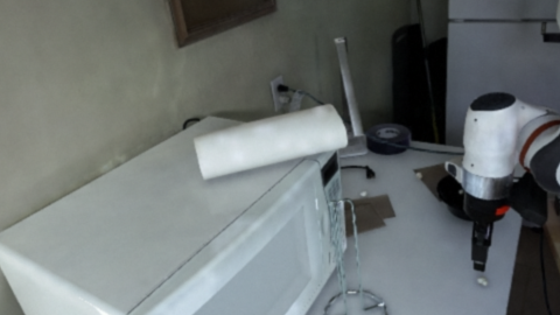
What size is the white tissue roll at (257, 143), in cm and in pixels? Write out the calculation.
Physical span ≈ 28.1 cm
Edges: (198, 157), (344, 123)
Apparent span = sqrt((344 - 198)^2 + (157 - 123)^2) = 150 px
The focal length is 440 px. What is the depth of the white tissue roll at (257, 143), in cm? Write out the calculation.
Distance = focal length * physical span / apparent span = 440 * 28.1 / 150 = 82.4 cm
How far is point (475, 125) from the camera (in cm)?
73.3
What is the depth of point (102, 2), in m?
0.905
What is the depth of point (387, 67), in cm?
252.1
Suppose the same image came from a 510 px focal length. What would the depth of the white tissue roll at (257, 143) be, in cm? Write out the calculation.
Distance = focal length * physical span / apparent span = 510 * 28.1 / 150 = 95.5 cm
